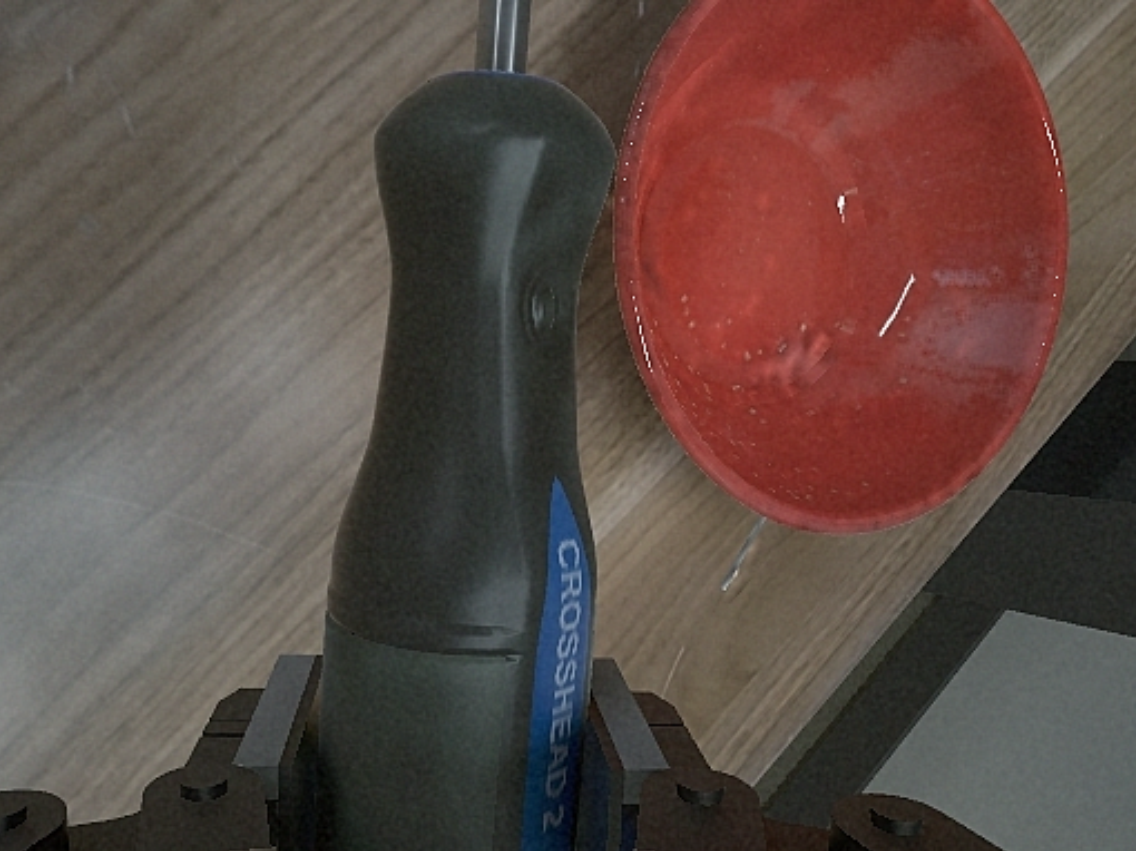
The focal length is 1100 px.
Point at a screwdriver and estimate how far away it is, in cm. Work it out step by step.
Position in the image: (404, 780)
Edge pixels: (356, 476), (583, 489)
Size in the image = sqrt((583 - 356)^2 + (489 - 476)^2) = 227 px
Real size: about 2.6 cm
Distance = focal length * real size / size in the image = 1100 * 2.6 / 227 = 12.6 cm
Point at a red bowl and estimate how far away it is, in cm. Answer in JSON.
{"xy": [896, 266], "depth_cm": 36.2}
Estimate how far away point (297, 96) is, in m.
0.29
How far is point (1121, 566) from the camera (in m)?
0.74
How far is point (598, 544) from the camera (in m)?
0.34
